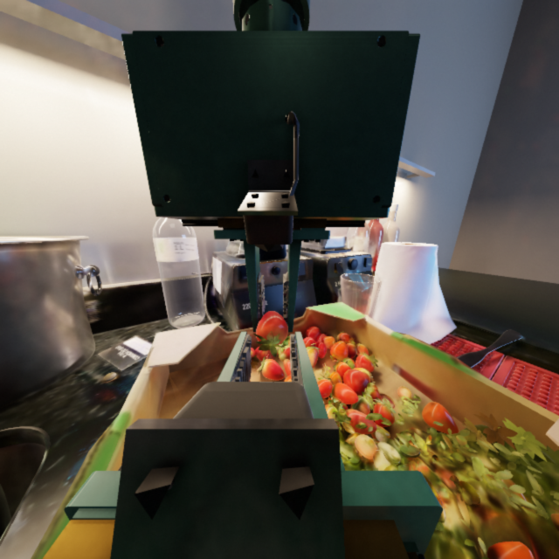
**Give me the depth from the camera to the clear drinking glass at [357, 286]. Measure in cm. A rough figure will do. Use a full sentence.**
The distance from the camera to the clear drinking glass at [357, 286] comes out to 33 centimetres.

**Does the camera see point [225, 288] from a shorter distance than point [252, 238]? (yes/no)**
No

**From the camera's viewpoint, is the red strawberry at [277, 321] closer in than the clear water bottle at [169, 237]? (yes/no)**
Yes

